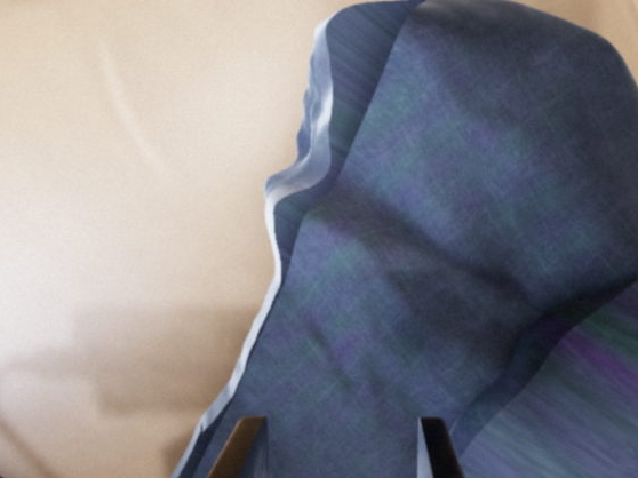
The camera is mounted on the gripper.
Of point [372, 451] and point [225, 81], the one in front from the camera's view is point [372, 451].
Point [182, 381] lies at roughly 0.217 m from the camera.
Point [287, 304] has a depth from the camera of 0.149 m.
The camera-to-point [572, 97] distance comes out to 0.131 m.
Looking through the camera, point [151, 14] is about 0.206 m away.
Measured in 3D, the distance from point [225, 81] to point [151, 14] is 0.043 m.
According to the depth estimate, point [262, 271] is 0.210 m from the camera.
